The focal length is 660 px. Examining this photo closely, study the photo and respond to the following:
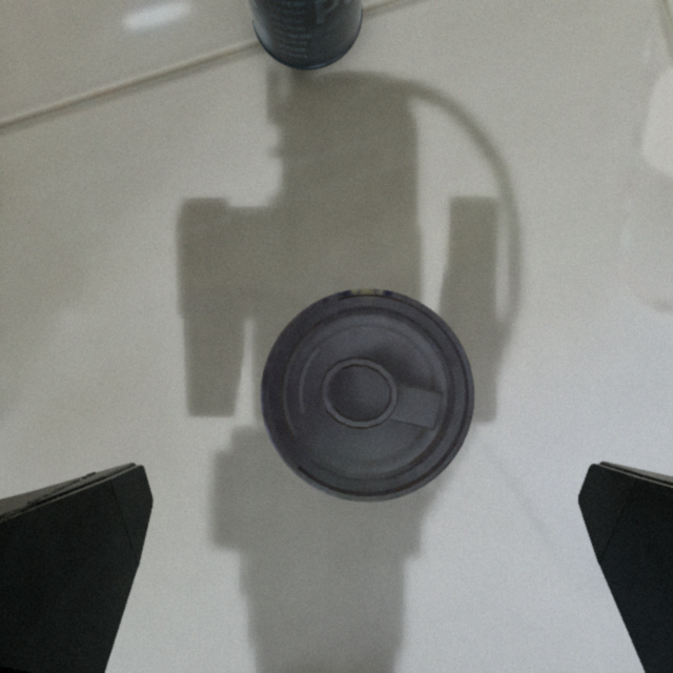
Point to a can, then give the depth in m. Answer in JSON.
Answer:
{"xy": [343, 368], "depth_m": 0.168}

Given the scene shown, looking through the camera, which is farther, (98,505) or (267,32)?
(267,32)

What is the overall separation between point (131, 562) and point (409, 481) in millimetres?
74

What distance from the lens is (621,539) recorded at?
115mm

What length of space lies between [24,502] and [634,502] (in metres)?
0.093

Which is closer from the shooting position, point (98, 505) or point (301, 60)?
point (98, 505)

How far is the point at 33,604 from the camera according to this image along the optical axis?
8.4 cm

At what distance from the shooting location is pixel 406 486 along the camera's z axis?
16.7 centimetres

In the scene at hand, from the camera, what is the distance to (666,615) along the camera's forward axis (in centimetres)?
10.1

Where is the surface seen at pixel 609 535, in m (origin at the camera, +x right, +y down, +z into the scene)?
(0.049, 0.036, 0.119)

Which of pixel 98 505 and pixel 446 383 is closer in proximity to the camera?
pixel 98 505

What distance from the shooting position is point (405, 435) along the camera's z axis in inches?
6.68

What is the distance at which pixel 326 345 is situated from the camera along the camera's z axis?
170 mm

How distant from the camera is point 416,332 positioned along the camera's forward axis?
169mm

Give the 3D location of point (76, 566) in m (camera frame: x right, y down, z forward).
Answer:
(-0.038, 0.034, 0.097)

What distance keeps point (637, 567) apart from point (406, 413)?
6.9 centimetres

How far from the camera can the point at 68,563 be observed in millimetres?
94
